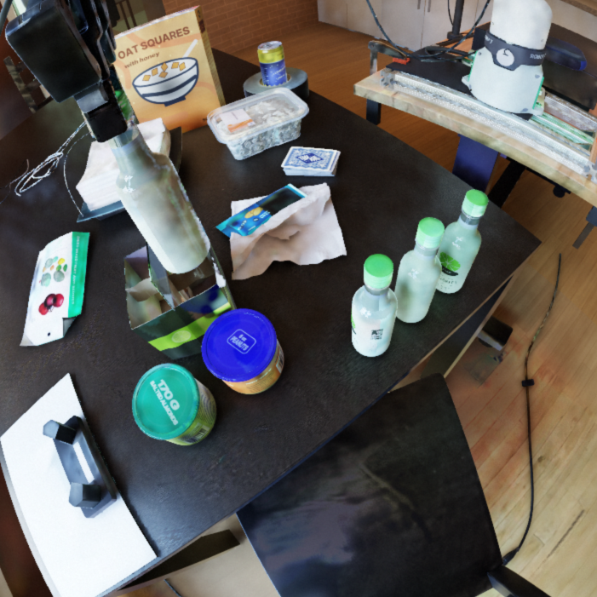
Euclidean the clear snack container near 251,123–the black chair near 399,551	0.839 m.
the black chair near 399,551 depth (from camera)	0.521 m.
the napkin near 289,231 z-depth	0.540 m.
estimated depth of the spot at pixel 29,526	0.353 m.
